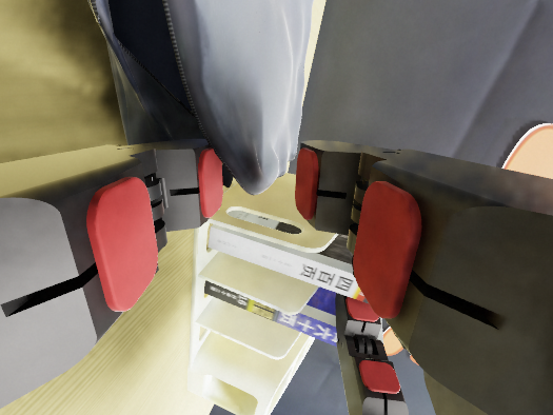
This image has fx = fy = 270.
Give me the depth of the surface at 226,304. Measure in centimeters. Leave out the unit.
38.6
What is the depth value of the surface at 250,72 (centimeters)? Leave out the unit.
16.2
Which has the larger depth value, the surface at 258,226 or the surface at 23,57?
surface at 258,226
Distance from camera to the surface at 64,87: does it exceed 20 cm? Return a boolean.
False
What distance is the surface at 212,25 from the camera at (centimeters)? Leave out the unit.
11.2
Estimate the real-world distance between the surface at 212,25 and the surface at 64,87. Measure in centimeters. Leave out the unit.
7.2
